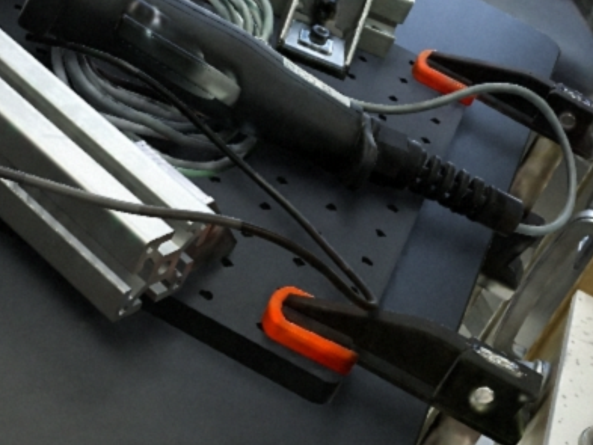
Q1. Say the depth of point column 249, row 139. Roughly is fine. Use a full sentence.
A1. The camera's distance to point column 249, row 139 comes out to 0.62 m.

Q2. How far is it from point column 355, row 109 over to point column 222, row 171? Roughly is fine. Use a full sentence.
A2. Point column 355, row 109 and point column 222, row 171 are 0.07 m apart.

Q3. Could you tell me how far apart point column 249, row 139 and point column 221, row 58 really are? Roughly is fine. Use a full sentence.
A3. Point column 249, row 139 and point column 221, row 58 are 0.05 m apart.

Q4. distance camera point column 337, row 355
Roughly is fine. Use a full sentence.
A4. In this image, the depth of point column 337, row 355 is roughly 0.52 m.

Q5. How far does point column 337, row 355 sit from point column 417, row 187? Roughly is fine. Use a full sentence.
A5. Between point column 417, row 187 and point column 337, row 355, the distance is 0.14 m.

